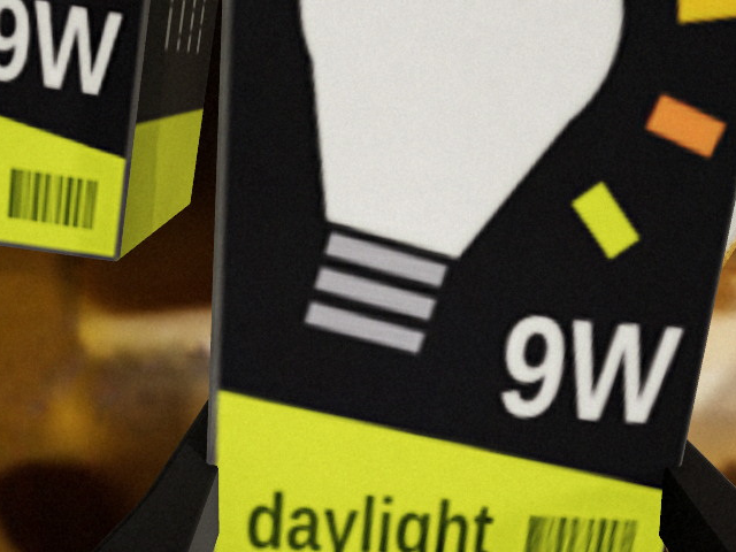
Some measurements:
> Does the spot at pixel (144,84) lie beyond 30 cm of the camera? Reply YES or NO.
NO.
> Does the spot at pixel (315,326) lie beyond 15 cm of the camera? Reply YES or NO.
NO.
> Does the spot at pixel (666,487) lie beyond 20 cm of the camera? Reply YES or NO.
NO.
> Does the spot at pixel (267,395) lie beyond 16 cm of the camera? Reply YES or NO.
NO.
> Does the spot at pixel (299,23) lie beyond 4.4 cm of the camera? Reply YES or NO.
YES.
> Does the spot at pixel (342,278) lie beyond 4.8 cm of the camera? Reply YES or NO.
YES.
